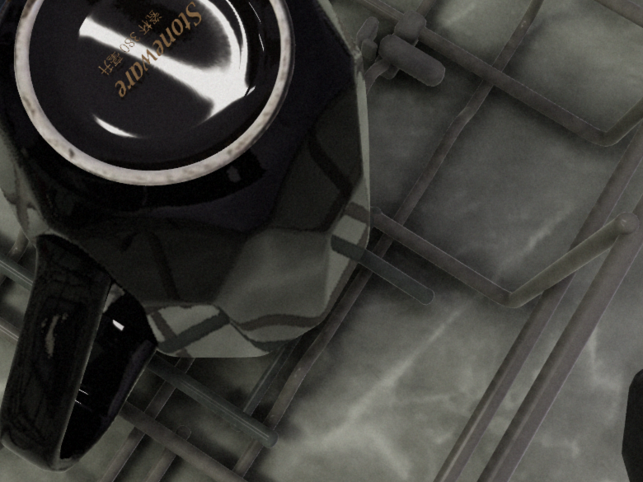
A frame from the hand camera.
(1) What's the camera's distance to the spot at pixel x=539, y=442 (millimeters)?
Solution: 274
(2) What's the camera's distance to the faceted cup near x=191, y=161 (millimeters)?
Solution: 162
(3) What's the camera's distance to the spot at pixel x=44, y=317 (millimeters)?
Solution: 191
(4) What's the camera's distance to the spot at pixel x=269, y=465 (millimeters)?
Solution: 269
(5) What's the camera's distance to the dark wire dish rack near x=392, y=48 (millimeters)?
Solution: 289
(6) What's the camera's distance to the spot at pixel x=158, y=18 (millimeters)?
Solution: 171
